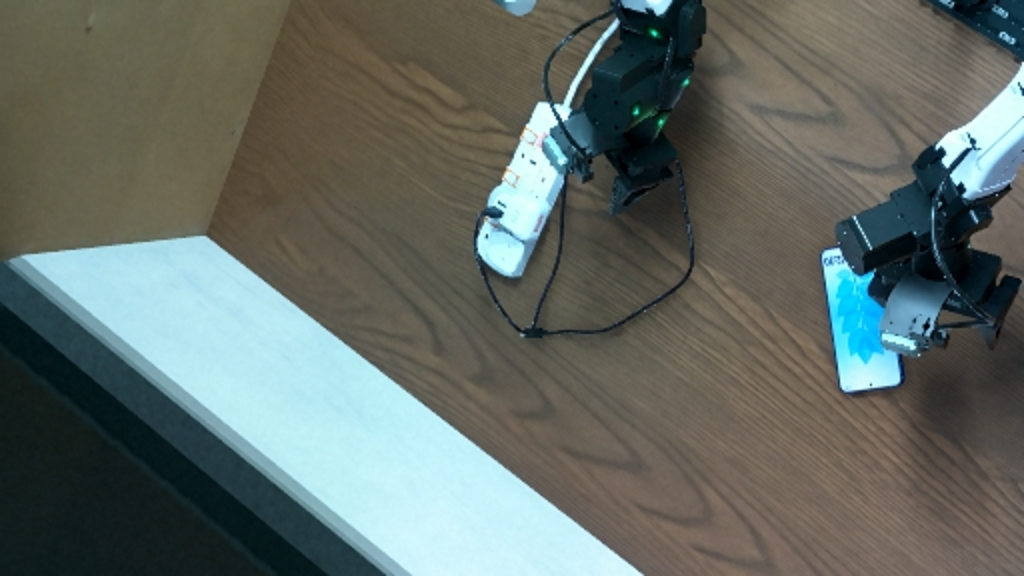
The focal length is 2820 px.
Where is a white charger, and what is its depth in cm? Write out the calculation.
Position in the image: (517, 207)
Opposite edges: (488, 200), (543, 224)
Size in pixels = sqrt((543 - 488)**2 + (224 - 200)**2) = 60 px
True size ~ 7.2 cm
Depth = focal length * true size / size in pixels = 2820 * 7.2 / 60 = 338.4 cm
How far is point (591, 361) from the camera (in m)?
3.234
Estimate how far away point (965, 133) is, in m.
2.559
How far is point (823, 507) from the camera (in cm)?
307.2
